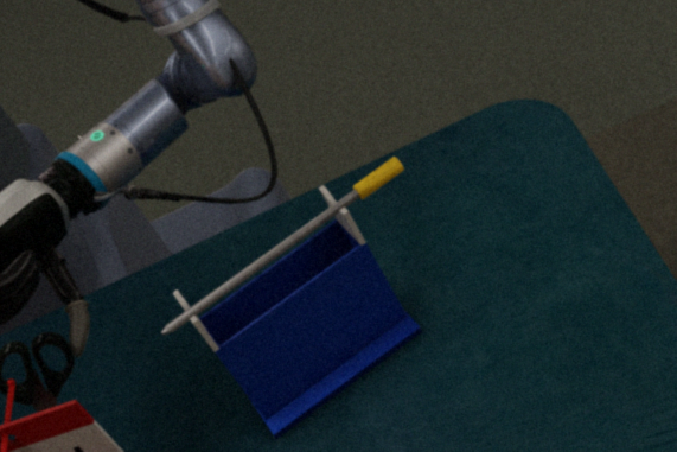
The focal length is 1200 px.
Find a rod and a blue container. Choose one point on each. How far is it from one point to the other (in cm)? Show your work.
Rod: at (389, 172), depth ≈ 100.0 cm
Blue container: at (292, 339), depth ≈ 102.2 cm
Offset across the image ≈ 16.4 cm
Depth offset = 102.2 - 100.0 = 2.2 cm
Total distance = √(offset across the image² + depth offset²) = √(16.4² + 2.2²) = 16.5 cm
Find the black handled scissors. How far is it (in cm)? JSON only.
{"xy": [38, 396], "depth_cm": 98.7}
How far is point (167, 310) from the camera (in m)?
1.220
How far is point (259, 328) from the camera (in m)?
0.999
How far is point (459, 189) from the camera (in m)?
1.166
